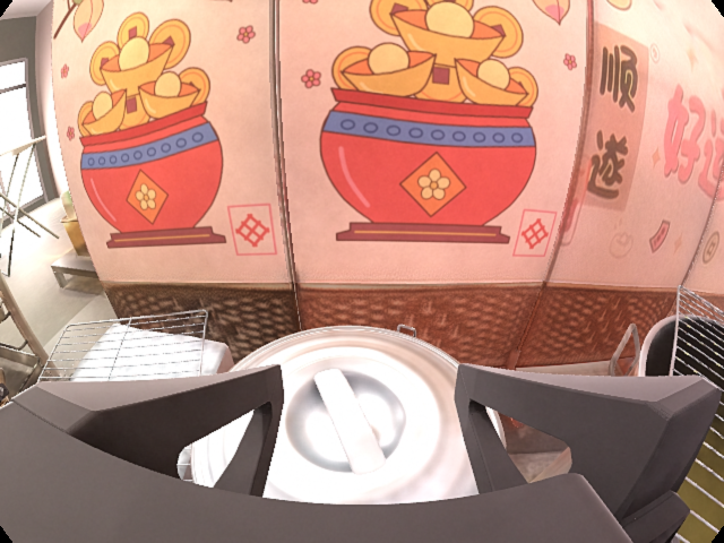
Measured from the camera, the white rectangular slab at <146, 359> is 44.2 cm away.
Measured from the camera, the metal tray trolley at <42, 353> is 48.0 cm away.
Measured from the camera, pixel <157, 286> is 54.1 cm away.
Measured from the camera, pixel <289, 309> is 57.5 cm away.
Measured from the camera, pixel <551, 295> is 56.3 cm away.
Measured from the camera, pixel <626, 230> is 45.9 cm away.
